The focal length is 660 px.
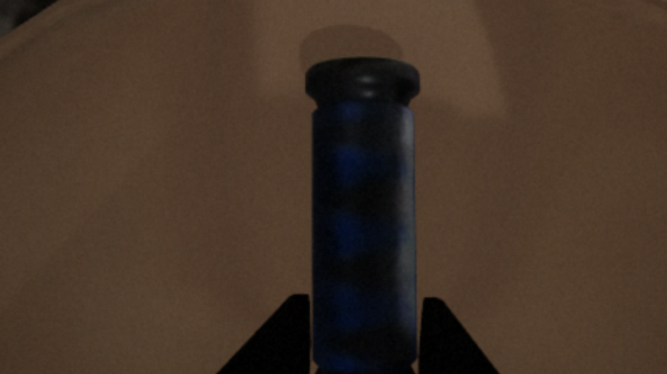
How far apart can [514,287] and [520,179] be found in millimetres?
23

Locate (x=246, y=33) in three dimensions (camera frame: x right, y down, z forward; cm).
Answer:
(-1.7, -3.0, 13.0)

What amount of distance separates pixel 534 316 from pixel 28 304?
90 mm

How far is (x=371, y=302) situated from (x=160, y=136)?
0.045 meters

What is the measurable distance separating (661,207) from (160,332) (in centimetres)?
8.7

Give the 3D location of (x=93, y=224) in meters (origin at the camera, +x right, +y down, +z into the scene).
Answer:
(-0.032, 0.005, 0.092)

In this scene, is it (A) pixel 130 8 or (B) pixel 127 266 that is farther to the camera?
(B) pixel 127 266

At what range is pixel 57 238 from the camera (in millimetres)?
81

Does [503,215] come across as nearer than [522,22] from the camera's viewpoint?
No

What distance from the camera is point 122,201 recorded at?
0.329 ft

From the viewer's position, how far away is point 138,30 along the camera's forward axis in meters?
0.085

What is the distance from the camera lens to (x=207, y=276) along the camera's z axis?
0.477ft

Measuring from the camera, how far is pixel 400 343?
0.106 metres

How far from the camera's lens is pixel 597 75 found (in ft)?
0.321

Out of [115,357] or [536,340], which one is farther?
[536,340]

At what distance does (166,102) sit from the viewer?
0.369ft

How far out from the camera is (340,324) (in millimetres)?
106
